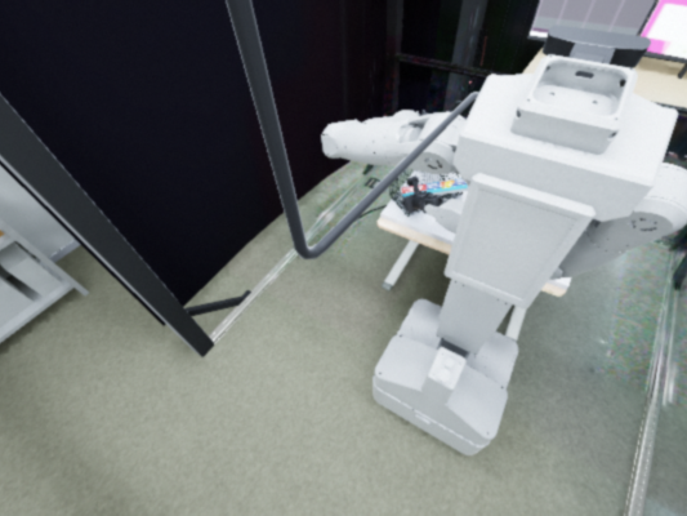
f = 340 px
Is the point at x=668, y=244 more distant from the camera than 100 cm?
yes

Depth to the point at x=224, y=341, please.
~186 cm

Work out how far the point at x=30, y=186 is from the point at x=224, y=341.
~115 cm

Can you tell how far the point at x=556, y=397 is from the camera?
~156 cm

In this picture, how far from the camera is the point at x=453, y=101?
~277 cm

